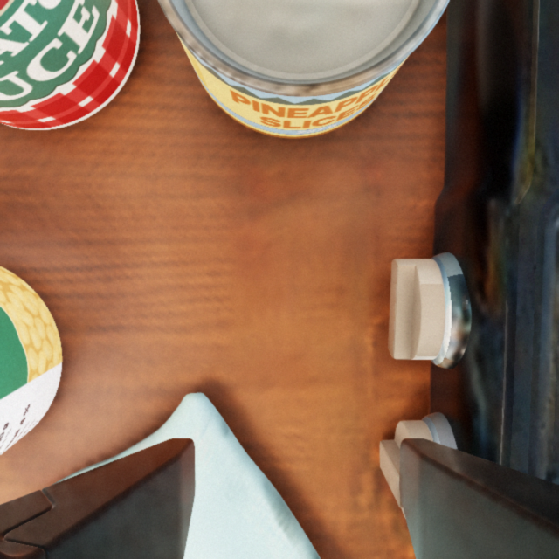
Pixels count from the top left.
Give me the range from the camera to the stove knob at (410, 338). (Unit: inches)
=> Roughly 6.2 in from the viewpoint.
Tell which is farther away: the spot at (55, 345) or the spot at (36, 45).
=> Looks like the spot at (55, 345).
Report the depth value at the spot at (127, 61). (Unit: inches)
=> Around 6.5 in.
Distance of the spot at (394, 127) from the lens? (Unit: inches)
=> It's about 6.9 in away.
What depth does the camera see the spot at (214, 396) at? (Unit: inches)
=> Around 7.1 in.
distance the stove knob at (410, 338) and the spot at (64, 496)
(Unit: inches)
=> ~4.5 in
Now determine: the spot at (64, 496) or the spot at (197, 13), which is farther from the camera?
=> I think the spot at (197, 13).
So how far is the spot at (394, 127) from the spot at (214, 396)? (Unit: inches)
=> Best guess: 4.1 in.
